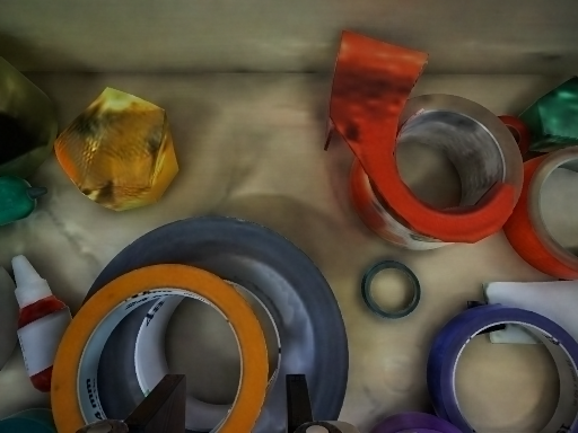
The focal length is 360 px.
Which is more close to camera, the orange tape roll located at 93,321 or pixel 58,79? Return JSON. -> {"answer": "orange tape roll located at 93,321"}
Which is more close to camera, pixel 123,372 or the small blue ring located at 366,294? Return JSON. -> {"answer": "pixel 123,372"}
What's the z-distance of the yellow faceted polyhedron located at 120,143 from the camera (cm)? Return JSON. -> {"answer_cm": 22.1}
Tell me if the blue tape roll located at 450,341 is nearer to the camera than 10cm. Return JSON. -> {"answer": false}
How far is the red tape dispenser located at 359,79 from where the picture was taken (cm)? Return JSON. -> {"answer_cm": 22.3}
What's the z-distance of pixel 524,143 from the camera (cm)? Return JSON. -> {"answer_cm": 25.9}
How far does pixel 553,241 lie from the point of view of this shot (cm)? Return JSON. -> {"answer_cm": 23.3}
